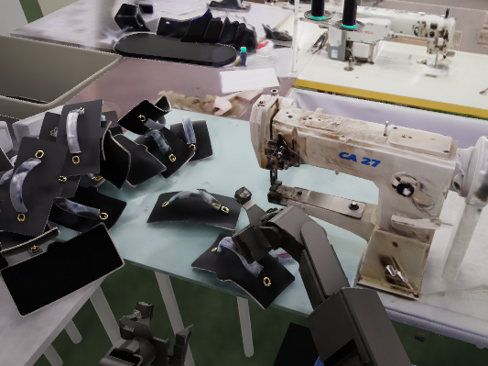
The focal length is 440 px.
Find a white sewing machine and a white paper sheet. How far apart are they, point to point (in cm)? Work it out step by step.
White sewing machine: pixel (403, 205), depth ≈ 94.3 cm
White paper sheet: pixel (238, 82), depth ≈ 186.7 cm
Gap in the image plane ≈ 66.6 cm
Depth gap = 186.7 - 94.3 = 92.4 cm
Distance = sqrt(gap in the image plane^2 + depth gap^2) = sqrt(66.6^2 + 92.4^2) = 113.9 cm
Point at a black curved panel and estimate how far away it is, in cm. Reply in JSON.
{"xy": [138, 117], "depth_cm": 136.4}
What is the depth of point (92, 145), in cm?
125.4
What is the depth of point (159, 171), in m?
1.33
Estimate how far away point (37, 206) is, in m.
1.16
